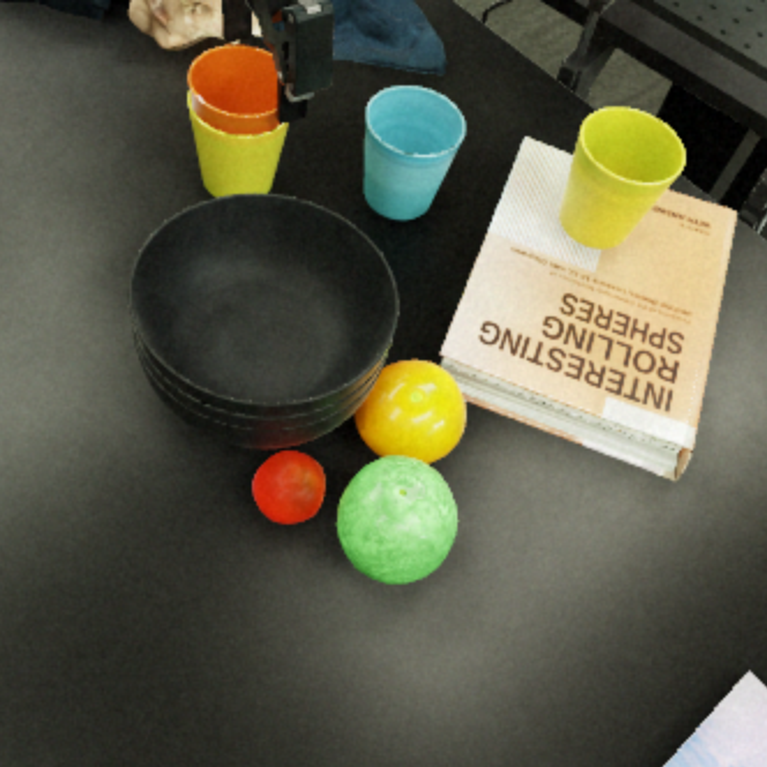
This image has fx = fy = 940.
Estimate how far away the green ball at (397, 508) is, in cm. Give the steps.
True span ~ 7.8 cm
Edge pixels: (397, 455), (397, 584)
Span in pixels = 584 - 455 = 129 px
Depth = focal length * true span / span in pixels = 940 * 7.8 / 129 = 56.8 cm
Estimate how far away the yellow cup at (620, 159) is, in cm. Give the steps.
True span ~ 10.2 cm
Edge pixels: (564, 229), (655, 118)
Span in pixels = sqrt((655 - 564)**2 + (229 - 118)**2) = 144 px
Depth = focal length * true span / span in pixels = 940 * 10.2 / 144 = 66.6 cm
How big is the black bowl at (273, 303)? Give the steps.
True span ~ 17.2 cm
Edge pixels: (129, 303), (399, 303)
Span in pixels = 399 - 129 = 270 px
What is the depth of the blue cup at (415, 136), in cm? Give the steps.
True span ~ 10.3 cm
Edge pixels: (415, 86), (415, 219)
Span in pixels = 219 - 86 = 133 px
Depth = focal length * true span / span in pixels = 940 * 10.3 / 133 = 72.8 cm
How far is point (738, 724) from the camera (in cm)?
57.4
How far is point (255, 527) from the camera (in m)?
0.61
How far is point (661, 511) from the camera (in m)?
0.66
